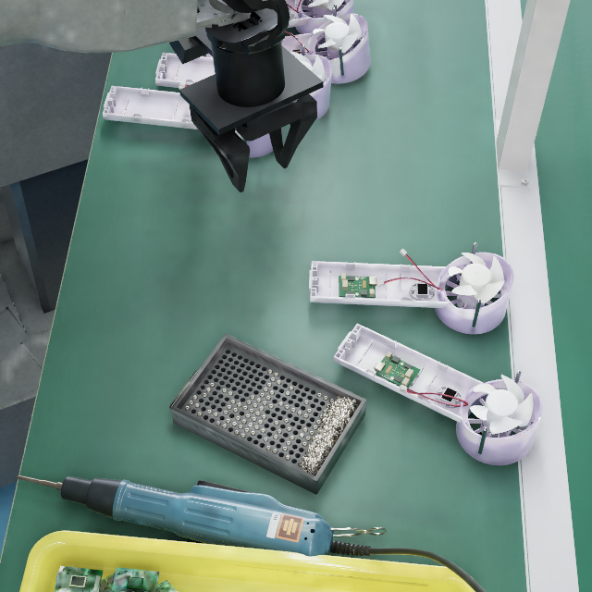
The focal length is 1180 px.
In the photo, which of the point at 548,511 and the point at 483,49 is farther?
the point at 483,49

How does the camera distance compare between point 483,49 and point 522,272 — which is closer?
point 522,272

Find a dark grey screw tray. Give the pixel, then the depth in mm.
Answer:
[269, 409], 971 mm

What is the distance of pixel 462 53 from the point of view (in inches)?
49.74

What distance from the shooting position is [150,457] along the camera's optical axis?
3.138 feet

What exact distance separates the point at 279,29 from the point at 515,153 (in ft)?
1.059

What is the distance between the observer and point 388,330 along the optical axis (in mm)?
1038

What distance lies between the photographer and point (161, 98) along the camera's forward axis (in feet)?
3.878

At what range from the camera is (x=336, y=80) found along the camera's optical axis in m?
1.222

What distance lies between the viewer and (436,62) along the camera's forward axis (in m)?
1.254

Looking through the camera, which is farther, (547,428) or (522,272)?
(522,272)

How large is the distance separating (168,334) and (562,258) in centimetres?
37.0

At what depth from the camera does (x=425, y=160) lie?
1165mm

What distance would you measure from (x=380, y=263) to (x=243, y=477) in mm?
253

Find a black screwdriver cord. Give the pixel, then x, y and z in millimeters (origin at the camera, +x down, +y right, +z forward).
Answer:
[353, 548], at (187, 43, 880)

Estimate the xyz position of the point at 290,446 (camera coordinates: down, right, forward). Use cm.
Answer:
(12.0, -0.4, 95.0)

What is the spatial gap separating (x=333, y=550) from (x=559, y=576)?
174mm

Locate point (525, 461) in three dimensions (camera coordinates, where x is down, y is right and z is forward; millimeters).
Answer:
(134, 186, 960)

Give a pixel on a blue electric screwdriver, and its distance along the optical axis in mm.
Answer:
(312, 535), 878 mm

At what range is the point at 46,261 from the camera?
156.2 centimetres
